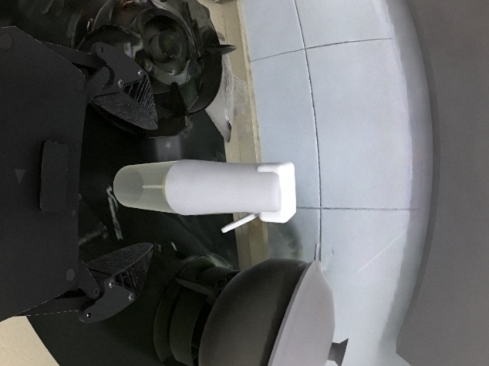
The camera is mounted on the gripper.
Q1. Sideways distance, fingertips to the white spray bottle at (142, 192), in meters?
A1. 0.020m left

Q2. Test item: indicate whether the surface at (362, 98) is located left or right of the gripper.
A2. right

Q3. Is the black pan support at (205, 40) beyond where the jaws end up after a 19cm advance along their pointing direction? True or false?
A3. false

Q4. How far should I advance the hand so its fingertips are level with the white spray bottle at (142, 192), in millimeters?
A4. roughly 6mm

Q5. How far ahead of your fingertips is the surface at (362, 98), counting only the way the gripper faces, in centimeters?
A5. roughly 18.4cm

